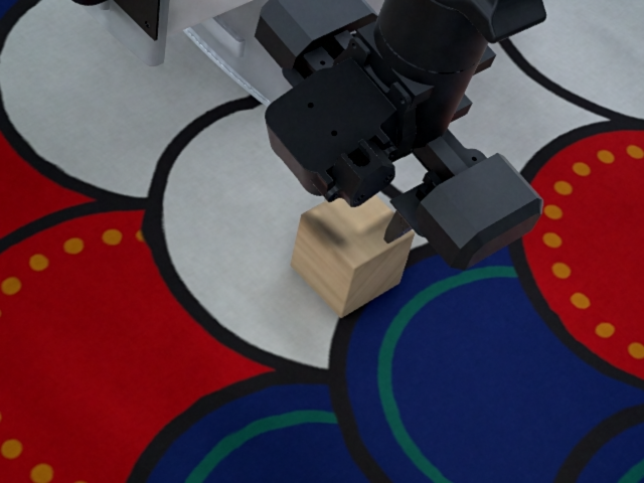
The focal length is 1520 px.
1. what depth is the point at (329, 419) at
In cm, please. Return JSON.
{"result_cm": 88}
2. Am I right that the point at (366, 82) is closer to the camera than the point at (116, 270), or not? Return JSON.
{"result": true}
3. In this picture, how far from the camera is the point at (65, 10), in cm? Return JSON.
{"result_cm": 107}
